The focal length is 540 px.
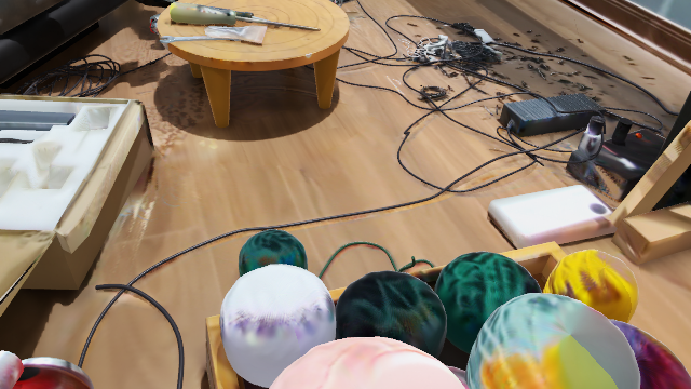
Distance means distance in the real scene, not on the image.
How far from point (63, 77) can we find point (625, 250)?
3.463 ft

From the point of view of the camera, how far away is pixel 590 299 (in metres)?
0.51

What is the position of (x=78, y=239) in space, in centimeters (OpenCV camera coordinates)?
(-31.2, 5.2, 63.2)

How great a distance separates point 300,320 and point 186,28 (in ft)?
2.19

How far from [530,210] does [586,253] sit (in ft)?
0.84

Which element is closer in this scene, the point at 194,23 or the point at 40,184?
the point at 40,184

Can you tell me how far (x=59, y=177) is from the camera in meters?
0.72

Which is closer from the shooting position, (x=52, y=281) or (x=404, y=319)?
(x=404, y=319)

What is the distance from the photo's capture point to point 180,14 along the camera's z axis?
0.94m

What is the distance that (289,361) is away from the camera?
457 millimetres

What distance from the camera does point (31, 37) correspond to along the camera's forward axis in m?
0.98

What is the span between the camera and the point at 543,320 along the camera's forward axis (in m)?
0.35

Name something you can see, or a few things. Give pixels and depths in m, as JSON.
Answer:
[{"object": "white power bank", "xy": [559, 225], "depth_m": 0.772}, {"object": "wooden frame stand", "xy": [641, 240], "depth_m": 0.740}, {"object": "brown cardboard box", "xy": [87, 230], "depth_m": 0.647}]

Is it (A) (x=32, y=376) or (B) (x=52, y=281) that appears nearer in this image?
(A) (x=32, y=376)

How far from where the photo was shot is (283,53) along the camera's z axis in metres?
0.89

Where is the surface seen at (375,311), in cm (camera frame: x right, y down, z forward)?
(2.7, 10.7, 49.4)

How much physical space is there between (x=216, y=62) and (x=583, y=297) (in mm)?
637

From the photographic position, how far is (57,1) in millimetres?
1055
